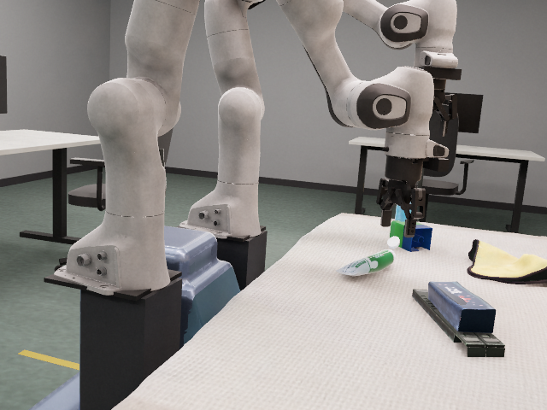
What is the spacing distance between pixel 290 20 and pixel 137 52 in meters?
0.288

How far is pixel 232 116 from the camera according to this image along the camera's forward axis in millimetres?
1440

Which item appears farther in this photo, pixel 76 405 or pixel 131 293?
pixel 76 405

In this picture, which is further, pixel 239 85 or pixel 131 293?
pixel 239 85

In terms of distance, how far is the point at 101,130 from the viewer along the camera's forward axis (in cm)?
99.4

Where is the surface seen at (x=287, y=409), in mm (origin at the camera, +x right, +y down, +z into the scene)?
(17, 252, 727)

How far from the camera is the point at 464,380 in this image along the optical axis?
836mm

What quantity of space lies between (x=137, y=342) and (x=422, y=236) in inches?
32.68

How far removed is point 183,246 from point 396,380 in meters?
0.644

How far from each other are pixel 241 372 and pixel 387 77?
65.2 centimetres

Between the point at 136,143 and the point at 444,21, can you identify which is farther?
the point at 444,21

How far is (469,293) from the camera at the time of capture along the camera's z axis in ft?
3.416

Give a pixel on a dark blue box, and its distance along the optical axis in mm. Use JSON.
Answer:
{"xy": [461, 309], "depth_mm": 958}

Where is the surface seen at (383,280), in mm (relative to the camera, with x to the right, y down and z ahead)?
(237, 163, 1272)

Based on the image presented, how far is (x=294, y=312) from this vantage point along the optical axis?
3.416 feet

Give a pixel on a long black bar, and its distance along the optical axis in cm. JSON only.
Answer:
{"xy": [488, 345], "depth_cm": 91.8}

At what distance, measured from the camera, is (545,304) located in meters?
1.186

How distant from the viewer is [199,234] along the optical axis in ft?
4.724

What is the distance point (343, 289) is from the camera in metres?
1.194

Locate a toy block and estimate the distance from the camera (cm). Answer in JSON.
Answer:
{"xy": [424, 234], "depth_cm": 157.1}
